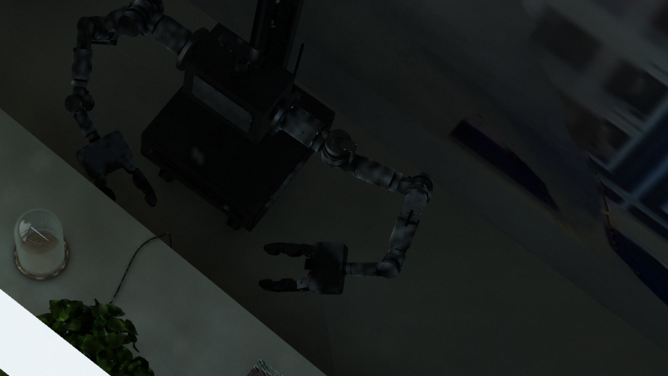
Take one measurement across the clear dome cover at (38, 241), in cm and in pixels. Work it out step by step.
True size: about 14.7 cm
Opposite edges: (15, 244), (63, 239)
Apparent size = sqrt((63 - 15)^2 + (244 - 239)^2) = 48 px
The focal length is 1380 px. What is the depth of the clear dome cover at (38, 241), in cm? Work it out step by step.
Depth = focal length * true size / apparent size = 1380 * 14.7 / 48 = 422.6 cm
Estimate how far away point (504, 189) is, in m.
5.219
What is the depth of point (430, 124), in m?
5.199
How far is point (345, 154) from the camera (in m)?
4.526
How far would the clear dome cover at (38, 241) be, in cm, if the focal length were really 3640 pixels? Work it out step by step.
Depth = focal length * true size / apparent size = 3640 * 14.7 / 48 = 1114.8 cm
